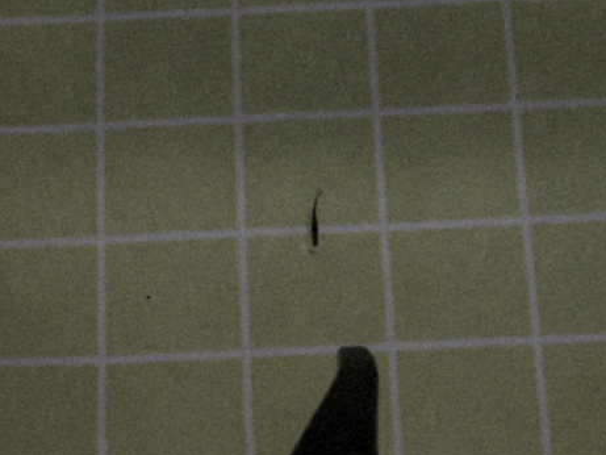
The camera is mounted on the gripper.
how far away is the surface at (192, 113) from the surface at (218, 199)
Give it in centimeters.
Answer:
3.1 cm
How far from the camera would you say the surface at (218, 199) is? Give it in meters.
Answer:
0.245 m
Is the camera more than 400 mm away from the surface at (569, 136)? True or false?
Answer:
False
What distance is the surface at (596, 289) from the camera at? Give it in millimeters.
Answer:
241 mm
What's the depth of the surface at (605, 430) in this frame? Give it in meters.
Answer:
0.235 m
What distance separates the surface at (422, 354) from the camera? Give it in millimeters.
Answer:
239 mm
